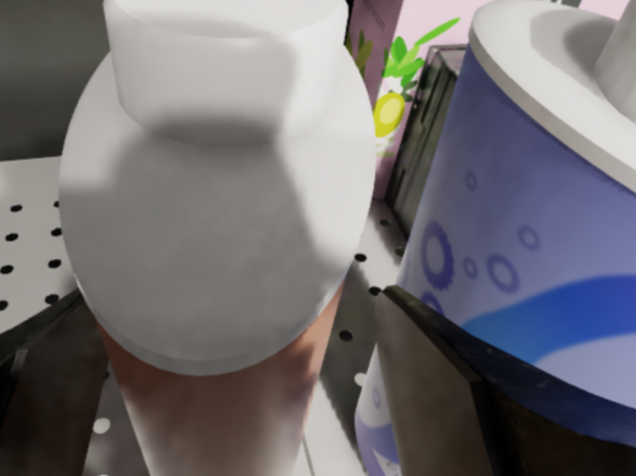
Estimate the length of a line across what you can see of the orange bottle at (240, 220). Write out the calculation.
Physical span ≈ 4.2 cm
Opposite edges: (59, 220), (365, 220)
Span in pixels = 365 − 59 = 306 px
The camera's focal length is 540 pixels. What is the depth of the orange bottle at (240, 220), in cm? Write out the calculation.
Depth = focal length × physical span / span in pixels = 540 × 4.2 / 306 = 7.4 cm
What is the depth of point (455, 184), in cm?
13.9
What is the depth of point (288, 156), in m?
0.082
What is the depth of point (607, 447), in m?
0.057
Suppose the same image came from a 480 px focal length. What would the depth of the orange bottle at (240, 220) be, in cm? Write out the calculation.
Depth = focal length × physical span / span in pixels = 480 × 4.2 / 306 = 6.6 cm
